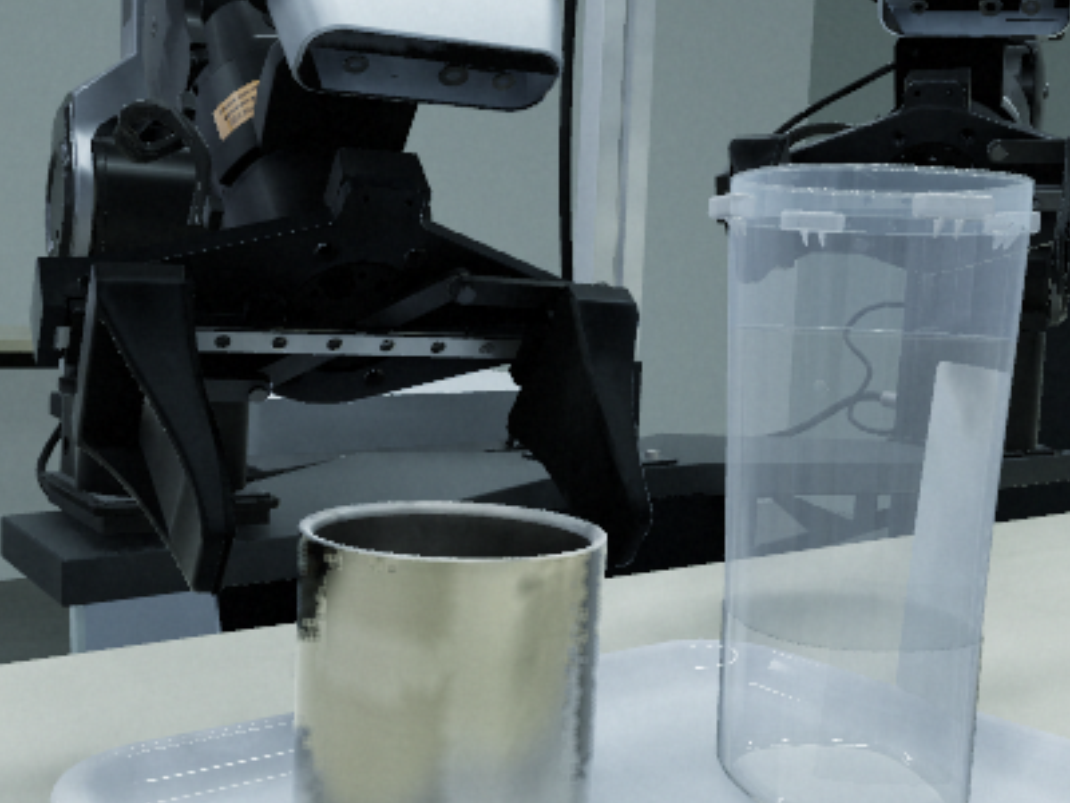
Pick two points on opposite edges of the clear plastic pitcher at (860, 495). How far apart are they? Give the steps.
Actual size ≈ 7.0 cm
Edges: (724, 495), (997, 495)
Apparent size = 997 − 724 = 273 px
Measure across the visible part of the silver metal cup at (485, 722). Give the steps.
Actual size ≈ 6.6 cm
Edges: (294, 712), (596, 728)
Apparent size = √((596 − 294)² + (728 − 712)²) = 302 px
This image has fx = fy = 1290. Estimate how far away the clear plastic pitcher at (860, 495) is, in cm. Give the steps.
Distance = focal length × actual size ÷ apparent size = 1290 × 7.0 ÷ 273 = 33.1 cm
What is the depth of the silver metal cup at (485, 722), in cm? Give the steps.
Distance = focal length × actual size ÷ apparent size = 1290 × 6.6 ÷ 302 = 28.2 cm
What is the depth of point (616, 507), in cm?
32.4
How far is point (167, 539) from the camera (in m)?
0.293
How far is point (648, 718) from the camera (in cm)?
41.5
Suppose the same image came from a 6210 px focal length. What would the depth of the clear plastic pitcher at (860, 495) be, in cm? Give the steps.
Distance = focal length × actual size ÷ apparent size = 6210 × 7.0 ÷ 273 = 159.2 cm
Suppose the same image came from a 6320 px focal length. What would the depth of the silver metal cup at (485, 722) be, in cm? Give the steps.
Distance = focal length × actual size ÷ apparent size = 6320 × 6.6 ÷ 302 = 138.1 cm
